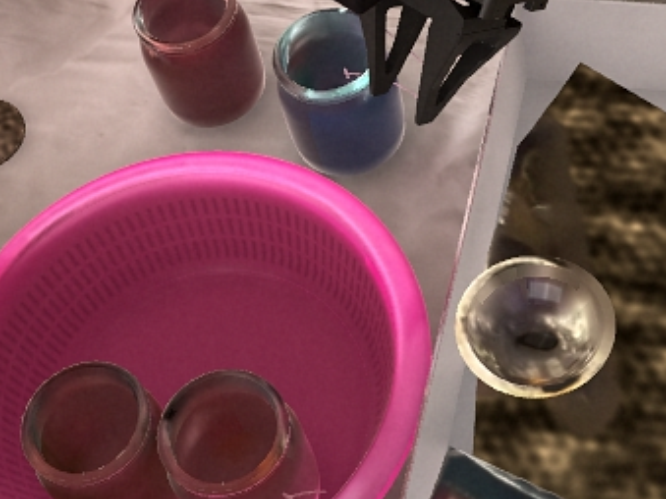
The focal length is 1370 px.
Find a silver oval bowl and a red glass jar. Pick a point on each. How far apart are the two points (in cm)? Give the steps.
Silver oval bowl: at (531, 301), depth ≈ 78.4 cm
Red glass jar: at (109, 476), depth ≈ 78.0 cm
Difference across the image ≈ 26.1 cm
Depth difference = 78.4 - 78.0 = 0.4 cm
Straight-line distance = √(difference across the image² + depth difference²) = √(26.1² + 0.4²) = 26.1 cm
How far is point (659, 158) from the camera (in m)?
0.85
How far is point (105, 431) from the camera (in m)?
0.89
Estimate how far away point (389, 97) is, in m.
0.93
